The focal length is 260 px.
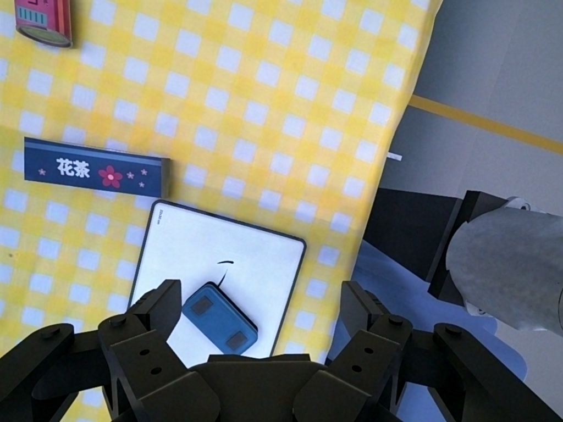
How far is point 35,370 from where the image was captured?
0.071 meters

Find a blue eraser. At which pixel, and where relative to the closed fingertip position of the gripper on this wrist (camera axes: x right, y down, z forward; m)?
(240, 330), offset (-0.049, 0.128, 0.234)

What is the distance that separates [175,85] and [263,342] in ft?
1.292

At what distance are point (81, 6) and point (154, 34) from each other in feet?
0.309

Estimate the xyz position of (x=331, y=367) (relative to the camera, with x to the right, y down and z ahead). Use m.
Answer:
(0.013, 0.040, 0.067)

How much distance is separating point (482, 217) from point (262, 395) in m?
0.428

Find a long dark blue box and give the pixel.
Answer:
(112,166)

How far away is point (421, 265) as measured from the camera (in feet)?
1.439

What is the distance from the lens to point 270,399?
65 millimetres

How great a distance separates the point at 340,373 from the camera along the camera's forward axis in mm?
65

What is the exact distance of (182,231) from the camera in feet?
1.243

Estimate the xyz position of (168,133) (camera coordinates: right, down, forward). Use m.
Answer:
(-0.156, -0.107, 0.363)

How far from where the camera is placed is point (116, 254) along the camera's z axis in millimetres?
383

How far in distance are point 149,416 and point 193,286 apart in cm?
36.5

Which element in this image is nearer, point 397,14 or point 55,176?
point 55,176

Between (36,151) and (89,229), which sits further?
(89,229)

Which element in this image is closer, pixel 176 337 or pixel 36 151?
pixel 36 151

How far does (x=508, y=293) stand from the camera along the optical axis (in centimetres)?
31.1

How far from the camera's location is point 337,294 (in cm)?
41.2
